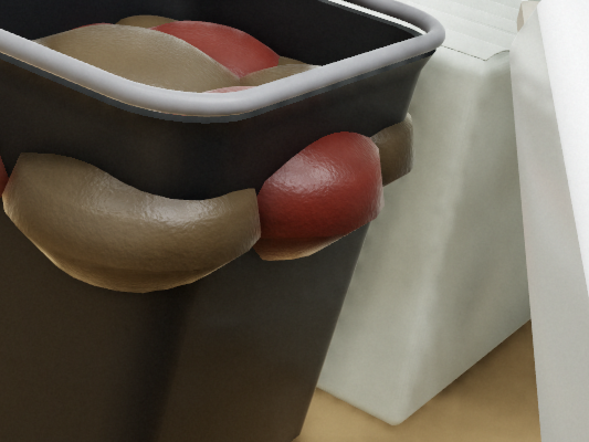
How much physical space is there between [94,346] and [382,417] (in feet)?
1.419

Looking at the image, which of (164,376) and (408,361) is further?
(408,361)

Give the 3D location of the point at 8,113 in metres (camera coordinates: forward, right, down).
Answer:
(0.885, -0.202, -0.076)

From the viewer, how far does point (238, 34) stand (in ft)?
3.826

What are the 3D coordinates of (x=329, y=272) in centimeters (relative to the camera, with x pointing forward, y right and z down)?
(110.0, 3.1, 4.5)

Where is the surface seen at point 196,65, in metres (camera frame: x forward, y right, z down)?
(1.050, -0.082, -0.129)

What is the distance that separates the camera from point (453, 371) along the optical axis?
134.9 centimetres

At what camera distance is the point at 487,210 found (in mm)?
1250

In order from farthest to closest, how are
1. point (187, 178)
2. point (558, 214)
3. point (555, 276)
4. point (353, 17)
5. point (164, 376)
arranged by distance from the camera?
point (353, 17)
point (164, 376)
point (187, 178)
point (558, 214)
point (555, 276)

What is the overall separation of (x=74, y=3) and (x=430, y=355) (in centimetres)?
48.8

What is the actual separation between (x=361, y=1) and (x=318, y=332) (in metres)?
0.300

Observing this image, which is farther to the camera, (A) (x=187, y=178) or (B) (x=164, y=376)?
(B) (x=164, y=376)

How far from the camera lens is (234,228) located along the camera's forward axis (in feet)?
2.861

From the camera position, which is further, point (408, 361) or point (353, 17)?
point (408, 361)

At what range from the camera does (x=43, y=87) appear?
0.851m

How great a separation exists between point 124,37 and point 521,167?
25.35 inches

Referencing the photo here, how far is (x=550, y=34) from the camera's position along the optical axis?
538 millimetres

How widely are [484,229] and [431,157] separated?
138mm

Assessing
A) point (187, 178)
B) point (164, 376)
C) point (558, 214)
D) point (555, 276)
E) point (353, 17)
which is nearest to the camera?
point (555, 276)

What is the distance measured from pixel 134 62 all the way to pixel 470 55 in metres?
0.307

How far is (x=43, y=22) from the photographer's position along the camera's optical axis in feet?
3.657

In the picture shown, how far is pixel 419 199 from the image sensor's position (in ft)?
3.867

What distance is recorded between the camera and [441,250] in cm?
118.7
